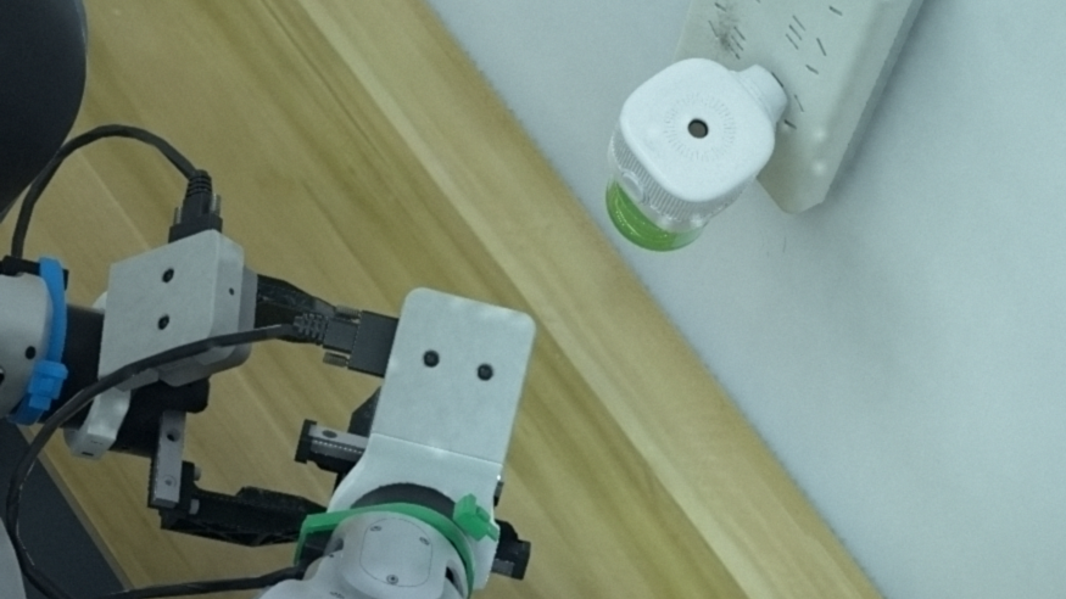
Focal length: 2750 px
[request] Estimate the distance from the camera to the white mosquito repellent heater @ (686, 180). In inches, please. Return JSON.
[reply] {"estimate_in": 41.9}
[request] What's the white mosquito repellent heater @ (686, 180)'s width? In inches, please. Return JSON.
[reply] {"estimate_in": 3.0}
